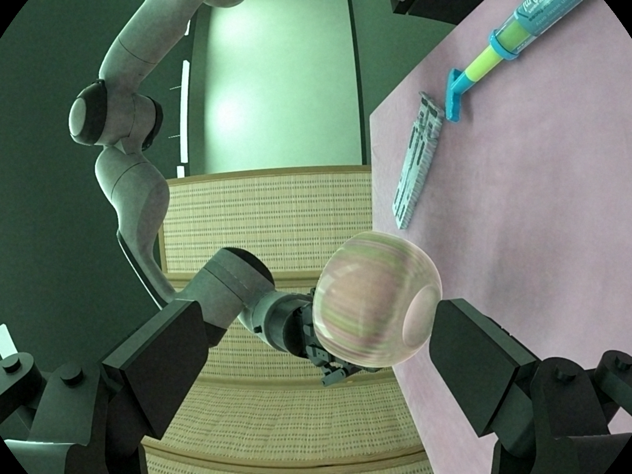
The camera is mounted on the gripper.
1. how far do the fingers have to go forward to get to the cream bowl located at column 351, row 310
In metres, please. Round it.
approx. 0.09m
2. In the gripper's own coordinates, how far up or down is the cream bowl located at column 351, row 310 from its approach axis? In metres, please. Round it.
0.04m down
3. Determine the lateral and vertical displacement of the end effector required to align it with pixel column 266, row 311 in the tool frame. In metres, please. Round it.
0.07m left, 0.12m down
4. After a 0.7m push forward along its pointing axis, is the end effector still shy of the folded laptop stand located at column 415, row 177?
no
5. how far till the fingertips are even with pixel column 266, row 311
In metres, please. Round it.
approx. 0.25m
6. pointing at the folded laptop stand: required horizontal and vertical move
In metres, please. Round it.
0.17m right, 0.07m up
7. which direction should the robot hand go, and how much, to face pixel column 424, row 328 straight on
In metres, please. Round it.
0.08m right, 0.06m down
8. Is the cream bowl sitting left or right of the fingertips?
right
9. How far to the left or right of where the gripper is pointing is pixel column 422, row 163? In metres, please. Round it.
0.17m right
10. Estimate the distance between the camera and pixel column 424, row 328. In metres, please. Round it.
approx. 0.18m
